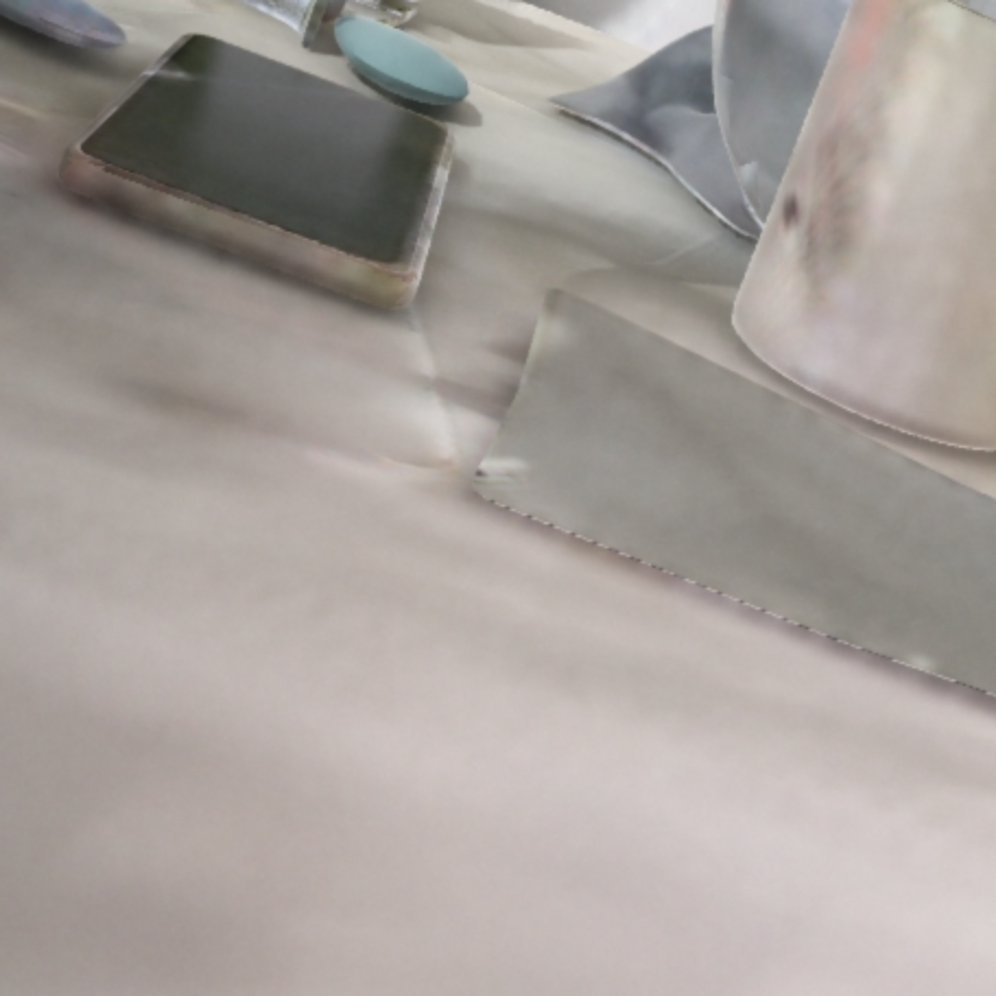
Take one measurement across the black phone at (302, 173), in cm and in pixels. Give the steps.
Actual span ≈ 8.0 cm
Edges: (111, 102), (434, 223)
Span in pixels = √((434 − 111)² + (223 − 102)²) = 345 px
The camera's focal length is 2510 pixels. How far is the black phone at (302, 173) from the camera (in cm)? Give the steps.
Distance = focal length × actual span ÷ span in pixels = 2510 × 8.0 ÷ 345 = 58.2 cm
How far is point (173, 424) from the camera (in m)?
0.448
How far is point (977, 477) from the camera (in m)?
0.615
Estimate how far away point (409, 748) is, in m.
0.392
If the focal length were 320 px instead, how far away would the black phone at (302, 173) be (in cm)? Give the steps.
Distance = focal length × actual span ÷ span in pixels = 320 × 8.0 ÷ 345 = 7.4 cm
